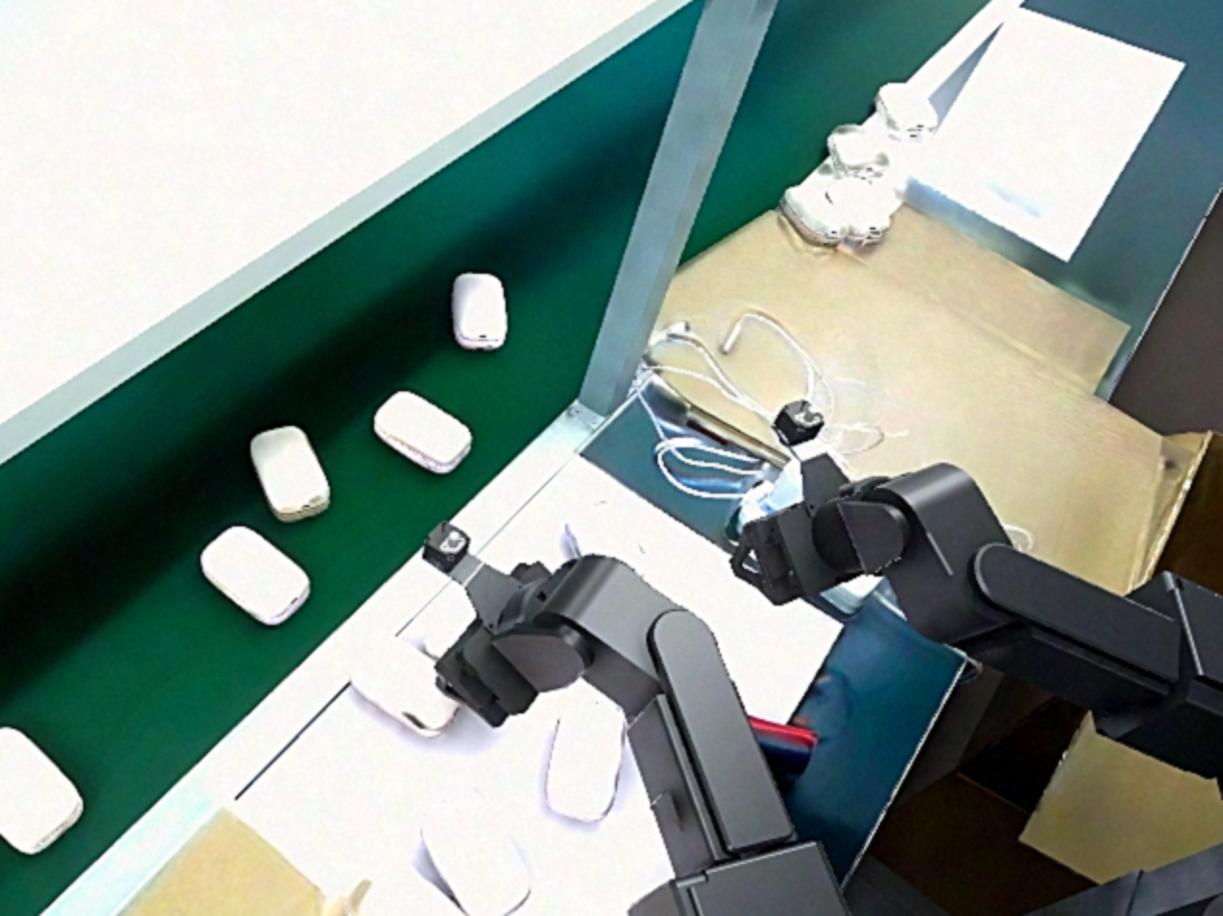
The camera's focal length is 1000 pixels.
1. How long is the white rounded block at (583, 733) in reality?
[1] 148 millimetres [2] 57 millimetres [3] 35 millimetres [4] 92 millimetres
4
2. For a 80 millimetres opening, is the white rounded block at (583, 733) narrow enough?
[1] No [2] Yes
2
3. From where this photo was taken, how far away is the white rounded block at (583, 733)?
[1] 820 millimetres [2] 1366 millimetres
1
